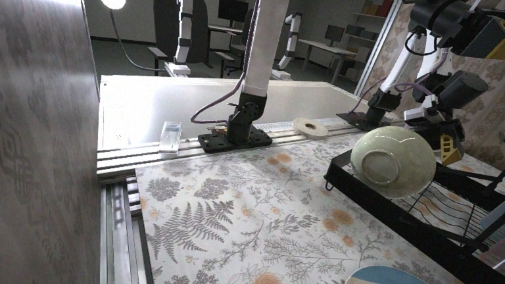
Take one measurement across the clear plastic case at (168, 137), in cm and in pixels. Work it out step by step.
True span ~ 4.6 cm
Edges: (160, 136), (180, 139)
Span in pixels = sqrt((180 - 160)**2 + (139 - 136)**2) = 20 px
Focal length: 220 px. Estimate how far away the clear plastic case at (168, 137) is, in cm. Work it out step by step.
Depth = focal length * true span / span in pixels = 220 * 4.6 / 20 = 50.6 cm
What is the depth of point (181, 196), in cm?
41.0
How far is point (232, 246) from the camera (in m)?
0.344
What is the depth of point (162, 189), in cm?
41.6
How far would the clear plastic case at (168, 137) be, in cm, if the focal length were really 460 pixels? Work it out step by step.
Depth = focal length * true span / span in pixels = 460 * 4.6 / 20 = 105.8 cm
